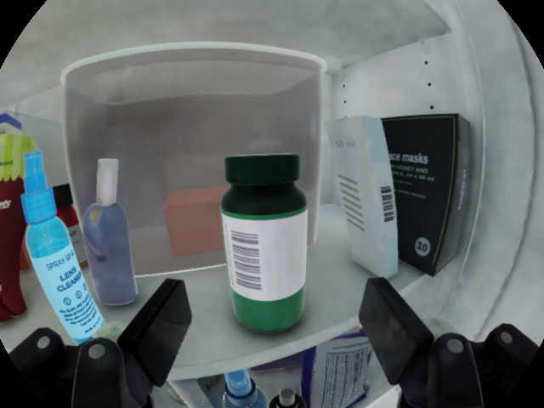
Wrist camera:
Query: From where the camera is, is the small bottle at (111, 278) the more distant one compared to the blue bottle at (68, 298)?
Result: Yes.
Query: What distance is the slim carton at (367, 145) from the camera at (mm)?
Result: Roughly 129 mm.
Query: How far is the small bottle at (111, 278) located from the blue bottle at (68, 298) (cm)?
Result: Roughly 4.9 cm.
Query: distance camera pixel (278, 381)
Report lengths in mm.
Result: Roughly 268 mm.
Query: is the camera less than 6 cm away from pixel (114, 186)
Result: No.
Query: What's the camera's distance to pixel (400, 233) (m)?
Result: Roughly 0.190 m.
